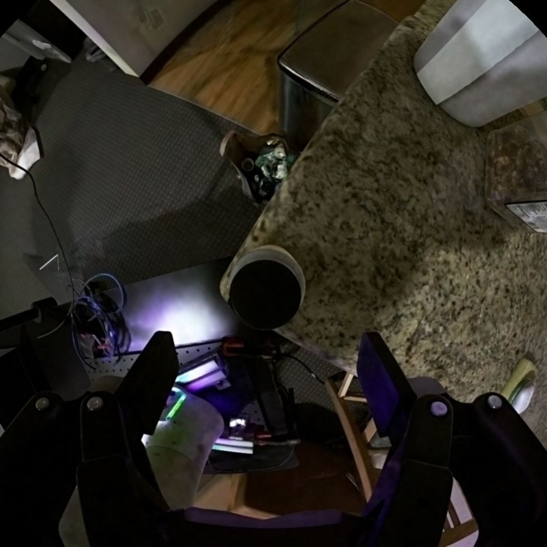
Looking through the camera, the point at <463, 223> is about 22.8 cm away.
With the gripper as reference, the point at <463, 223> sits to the right.
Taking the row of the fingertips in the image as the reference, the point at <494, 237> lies above it.
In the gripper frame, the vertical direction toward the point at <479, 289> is down.
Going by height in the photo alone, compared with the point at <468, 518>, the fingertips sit higher.
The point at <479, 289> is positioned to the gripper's right.
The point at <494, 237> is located 32.3 cm from the end effector's fingertips.
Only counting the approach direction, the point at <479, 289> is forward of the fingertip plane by 13.1 cm.
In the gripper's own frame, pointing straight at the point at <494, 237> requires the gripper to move up.
